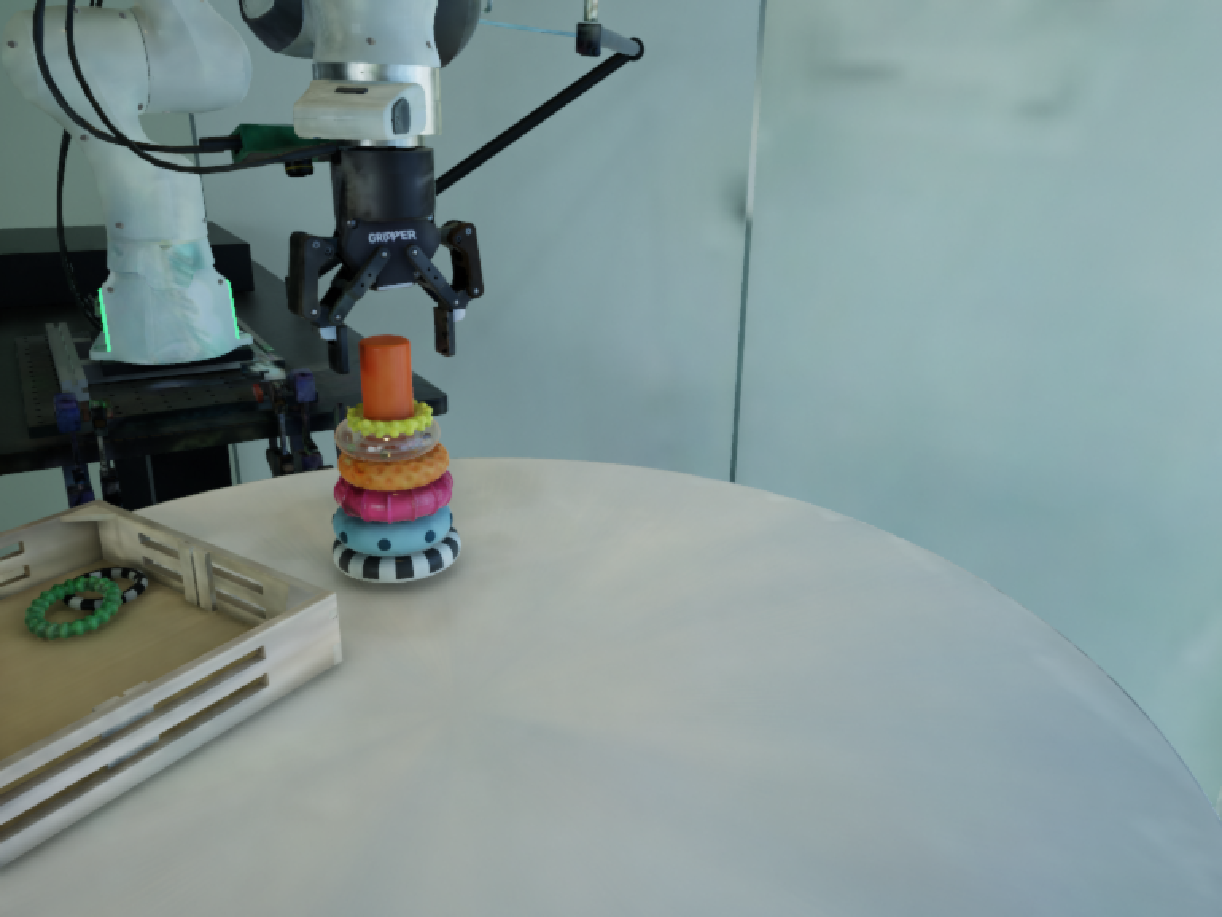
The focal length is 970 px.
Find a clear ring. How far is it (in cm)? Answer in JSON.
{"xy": [404, 449], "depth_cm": 75.1}
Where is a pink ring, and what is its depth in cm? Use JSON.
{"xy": [360, 505], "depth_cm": 76.0}
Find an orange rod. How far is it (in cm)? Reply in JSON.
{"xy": [390, 360], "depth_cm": 74.5}
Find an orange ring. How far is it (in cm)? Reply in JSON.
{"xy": [395, 472], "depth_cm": 75.2}
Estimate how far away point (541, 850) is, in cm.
51.9
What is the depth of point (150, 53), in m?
1.055
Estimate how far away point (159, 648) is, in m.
0.685
